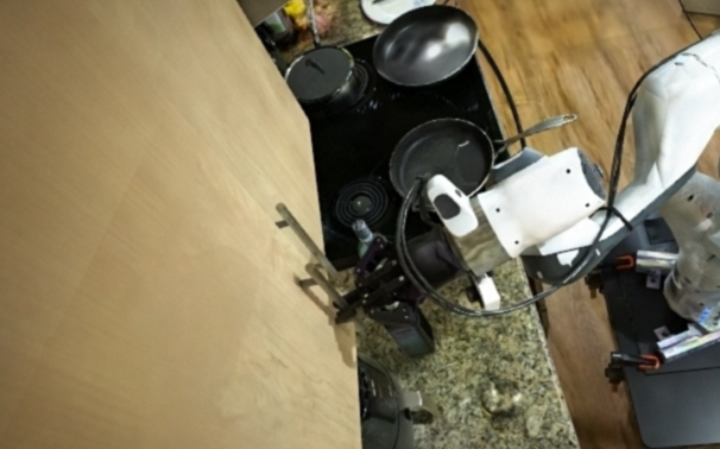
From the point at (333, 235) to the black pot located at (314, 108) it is 0.4m.
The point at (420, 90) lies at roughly 1.8m from the camera.
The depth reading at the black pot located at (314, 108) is 1.8m.
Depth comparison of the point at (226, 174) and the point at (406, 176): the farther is the point at (406, 176).
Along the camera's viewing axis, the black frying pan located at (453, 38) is 1.9m out.
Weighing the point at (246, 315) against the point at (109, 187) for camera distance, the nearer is the point at (109, 187).
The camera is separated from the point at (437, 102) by 1.8m.
